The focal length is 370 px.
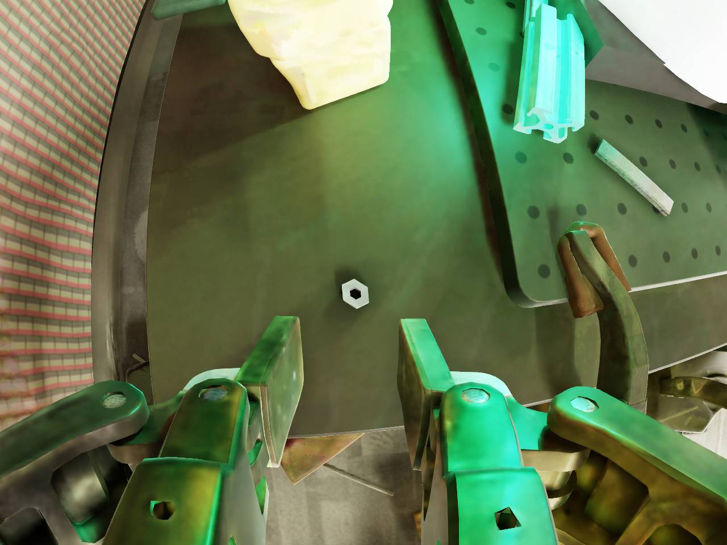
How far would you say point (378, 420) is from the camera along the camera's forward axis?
144mm

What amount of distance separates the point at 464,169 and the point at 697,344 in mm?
168

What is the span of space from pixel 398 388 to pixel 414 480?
91.3 cm

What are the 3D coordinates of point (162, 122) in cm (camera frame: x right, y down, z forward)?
(-10.4, -7.8, 16.3)

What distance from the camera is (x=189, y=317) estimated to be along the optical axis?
0.492 feet

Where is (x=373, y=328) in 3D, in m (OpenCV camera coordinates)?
(0.004, 0.023, 0.150)

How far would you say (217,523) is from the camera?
3.0 cm

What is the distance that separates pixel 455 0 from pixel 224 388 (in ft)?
0.69

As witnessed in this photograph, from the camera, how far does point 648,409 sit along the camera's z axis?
0.64 meters

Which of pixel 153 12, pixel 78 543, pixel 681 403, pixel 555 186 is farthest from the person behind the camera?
pixel 681 403

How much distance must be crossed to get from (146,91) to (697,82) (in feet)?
4.50

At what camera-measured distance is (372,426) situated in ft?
0.47

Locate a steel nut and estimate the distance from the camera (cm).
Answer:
[354,302], 14.6 cm

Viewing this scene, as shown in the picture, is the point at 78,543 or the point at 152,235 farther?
the point at 152,235

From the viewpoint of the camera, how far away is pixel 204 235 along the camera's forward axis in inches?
6.10

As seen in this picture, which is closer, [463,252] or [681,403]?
[463,252]

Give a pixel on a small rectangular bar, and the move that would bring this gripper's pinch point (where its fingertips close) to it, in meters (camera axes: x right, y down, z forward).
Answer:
(641, 180), offset (0.140, -0.067, 0.039)

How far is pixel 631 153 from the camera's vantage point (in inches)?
5.90

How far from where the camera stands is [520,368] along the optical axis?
148 mm
